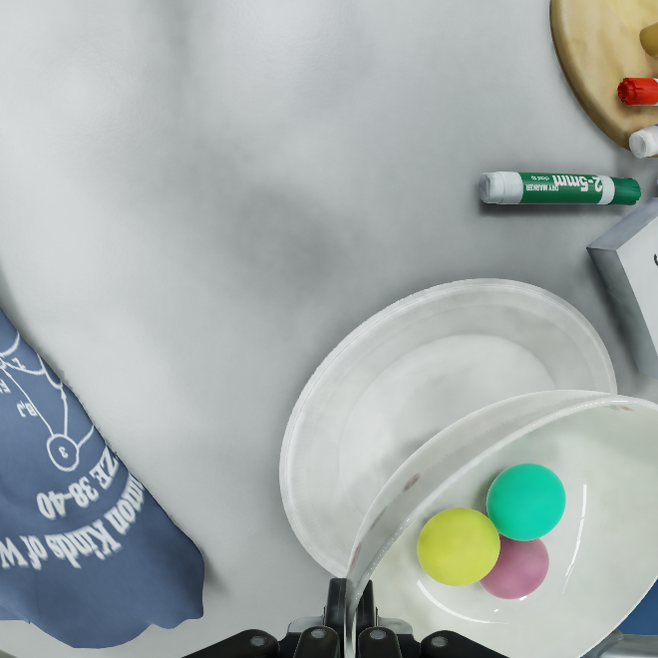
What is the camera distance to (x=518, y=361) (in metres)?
0.280

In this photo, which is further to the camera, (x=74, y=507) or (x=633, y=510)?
(x=74, y=507)

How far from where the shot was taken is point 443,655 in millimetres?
112

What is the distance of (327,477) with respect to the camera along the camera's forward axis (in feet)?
0.895

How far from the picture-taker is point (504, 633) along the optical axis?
0.709ft

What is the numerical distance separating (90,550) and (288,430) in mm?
156

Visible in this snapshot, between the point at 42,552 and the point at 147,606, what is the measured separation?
0.073m

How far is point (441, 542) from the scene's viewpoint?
189 millimetres

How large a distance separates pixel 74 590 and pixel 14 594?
0.041 m

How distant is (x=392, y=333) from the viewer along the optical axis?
0.803 feet

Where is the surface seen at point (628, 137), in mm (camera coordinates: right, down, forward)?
(198, -122, 243)

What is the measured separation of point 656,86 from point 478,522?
0.931 feet

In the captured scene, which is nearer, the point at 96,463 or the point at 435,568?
the point at 435,568

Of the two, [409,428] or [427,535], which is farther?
[409,428]

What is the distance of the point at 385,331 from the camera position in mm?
243

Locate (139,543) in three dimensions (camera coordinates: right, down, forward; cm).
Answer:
(-12.0, 13.7, 25.7)

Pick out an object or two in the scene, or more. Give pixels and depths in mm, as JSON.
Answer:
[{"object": "wooden mug tree", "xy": [592, 12], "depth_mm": 220}, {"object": "yellow ball", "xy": [456, 550], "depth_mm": 184}, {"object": "green ball", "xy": [511, 498], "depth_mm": 191}]

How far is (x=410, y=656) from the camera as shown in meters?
0.119
